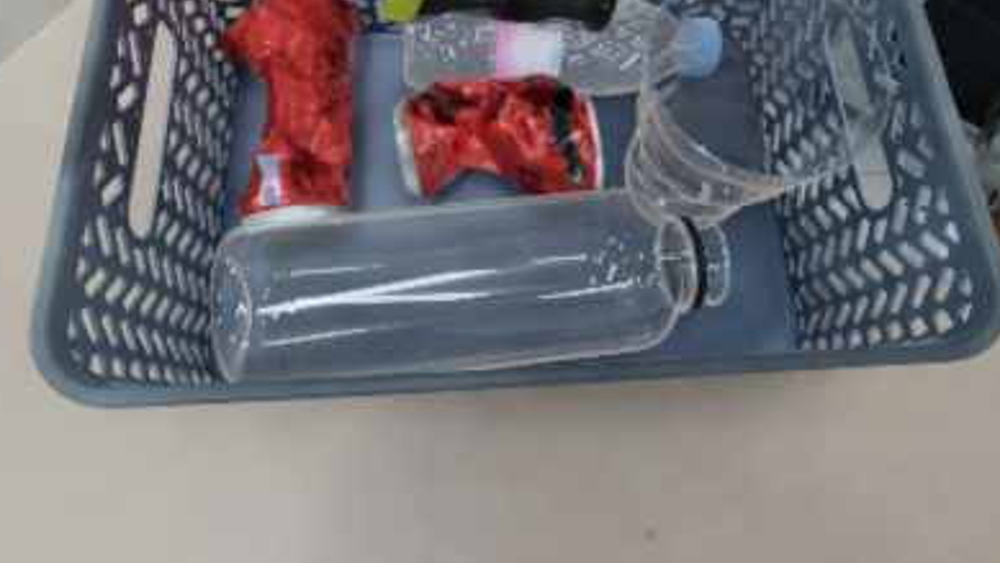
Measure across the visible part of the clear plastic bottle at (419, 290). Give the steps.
True size ≈ 21.2 cm
Edge pixels: (211, 310), (729, 261)
Apparent size = √((729 - 211)² + (310 - 261)²) = 520 px
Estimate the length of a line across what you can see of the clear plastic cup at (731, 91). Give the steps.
True size ≈ 9.4 cm
Edge pixels: (643, 77), (886, 118)
Apparent size = √((886 - 643)² + (118 - 77)²) = 246 px
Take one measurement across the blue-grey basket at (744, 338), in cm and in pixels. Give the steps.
True size ≈ 31.5 cm
Edge pixels: (69, 119), (945, 74)
Apparent size = √((945 - 69)² + (119 - 74)²) = 877 px
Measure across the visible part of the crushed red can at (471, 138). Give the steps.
True size ≈ 9.4 cm
Edge pixels: (396, 143), (598, 132)
Apparent size = √((598 - 396)² + (143 - 132)²) = 202 px
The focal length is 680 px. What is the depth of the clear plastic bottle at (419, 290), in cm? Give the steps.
Distance = focal length · true size / apparent size = 680 · 21.2 / 520 = 27.7 cm
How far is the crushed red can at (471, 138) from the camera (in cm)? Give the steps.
Distance = focal length · true size / apparent size = 680 · 9.4 / 202 = 31.6 cm
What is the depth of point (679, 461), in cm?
31.8
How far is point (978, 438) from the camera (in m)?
0.330
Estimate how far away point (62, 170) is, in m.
0.215
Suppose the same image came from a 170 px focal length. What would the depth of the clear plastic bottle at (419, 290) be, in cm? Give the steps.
Distance = focal length · true size / apparent size = 170 · 21.2 / 520 = 6.9 cm
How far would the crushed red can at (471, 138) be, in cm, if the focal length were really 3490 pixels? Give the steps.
Distance = focal length · true size / apparent size = 3490 · 9.4 / 202 = 162.4 cm
